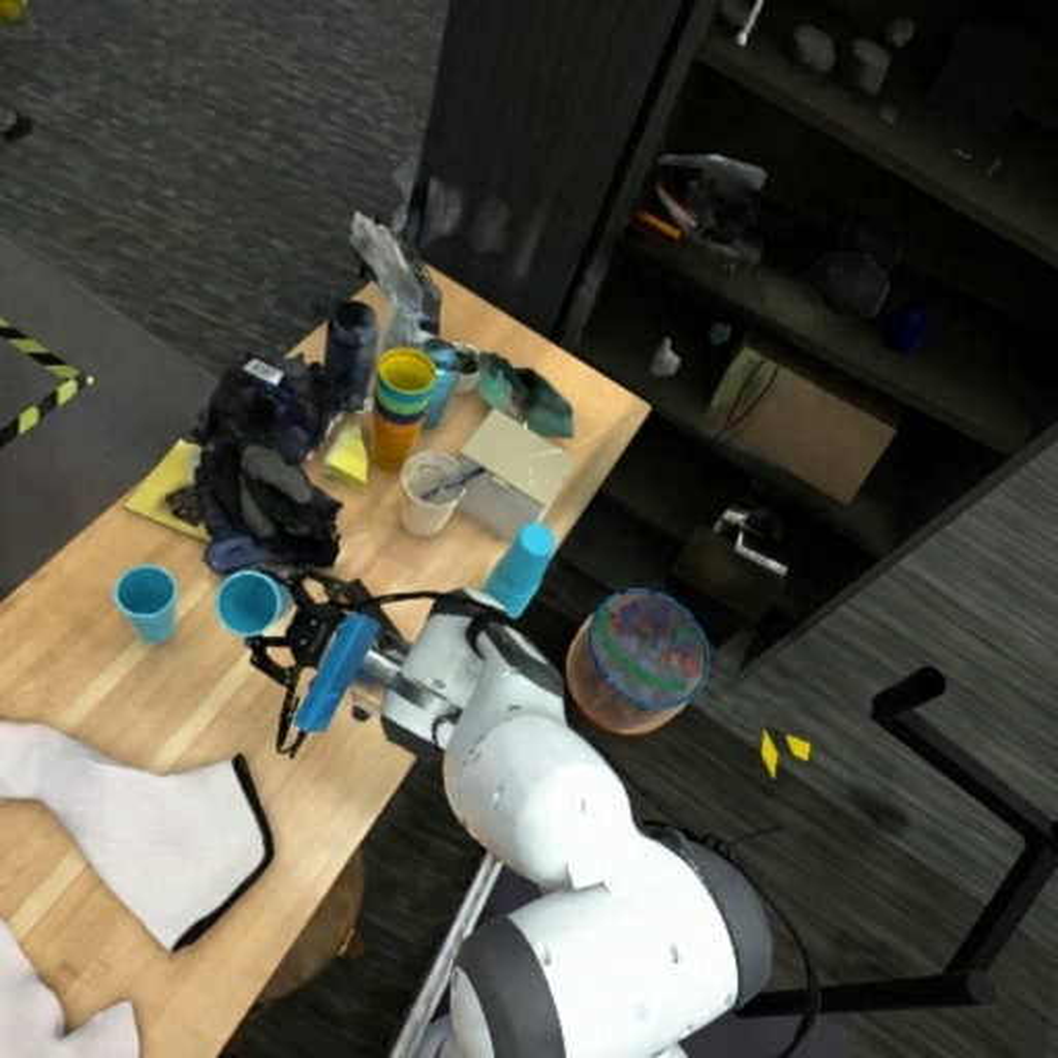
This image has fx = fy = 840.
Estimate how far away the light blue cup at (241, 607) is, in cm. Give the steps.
Real size ≈ 7.9 cm
Edge pixels: (222, 623), (274, 582)
Size in pixels = √((274 - 222)² + (623 - 582)²) = 66 px
Depth = focal length × real size / size in pixels = 840 × 7.9 / 66 = 100.5 cm
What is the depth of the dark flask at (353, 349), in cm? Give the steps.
Real size ≈ 8.7 cm
Edge pixels: (324, 346), (378, 352)
Size in pixels = √((378 - 324)² + (352 - 346)²) = 54 px
Depth = focal length × real size / size in pixels = 840 × 8.7 / 54 = 135.3 cm
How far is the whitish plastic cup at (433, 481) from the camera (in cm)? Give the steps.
Real size ≈ 13.2 cm
Edge pixels: (403, 522), (451, 458)
Size in pixels = √((451 - 403)² + (522 - 458)²) = 80 px
Depth = focal length × real size / size in pixels = 840 × 13.2 / 80 = 138.6 cm
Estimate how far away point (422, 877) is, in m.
2.083
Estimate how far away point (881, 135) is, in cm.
143.1
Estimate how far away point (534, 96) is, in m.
1.589
